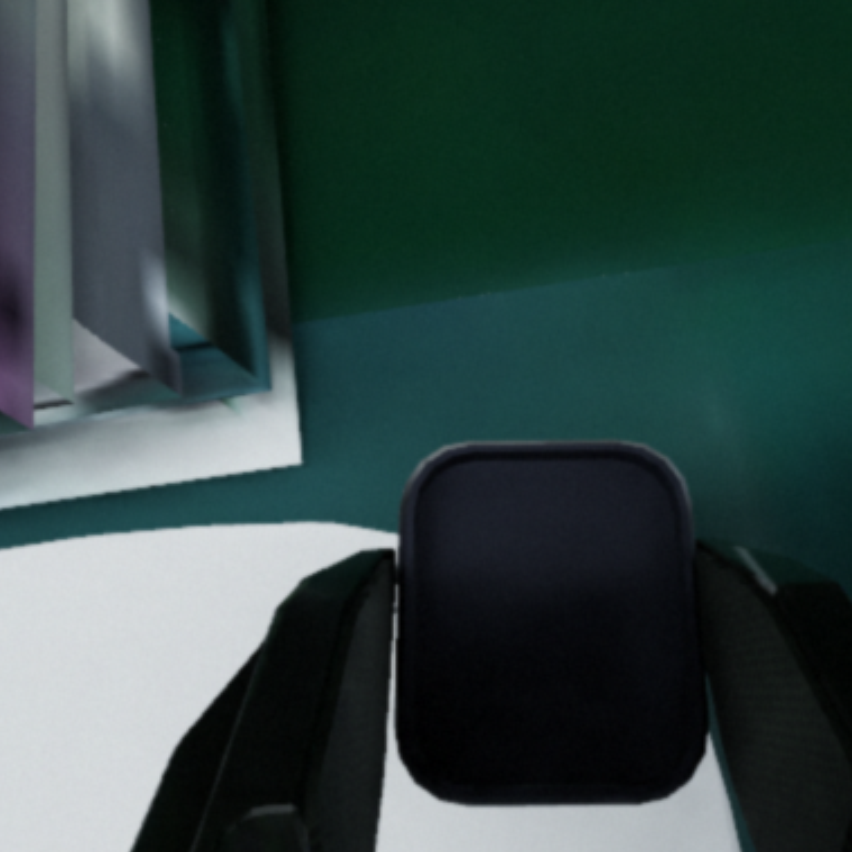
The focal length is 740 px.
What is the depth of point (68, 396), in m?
0.136
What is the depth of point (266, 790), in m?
0.057
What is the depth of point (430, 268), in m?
0.181
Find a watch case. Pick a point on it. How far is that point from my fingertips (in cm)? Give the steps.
Where the fingertips would meet: at (544, 563), depth ≈ 10.9 cm
Watch case: at (527, 538), depth ≈ 10.3 cm
Ahead = object depth − fingertip depth = 10.3 − 10.9 = -0.6 cm
Right of the fingertips ≈ -0.3 cm
Down from the fingertips ≈ -0.4 cm
Straight-line distance = √(ahead² + right² + down²) = √((-0.6)² + (-0.3)² + (-0.4)²) = 0.8 cm
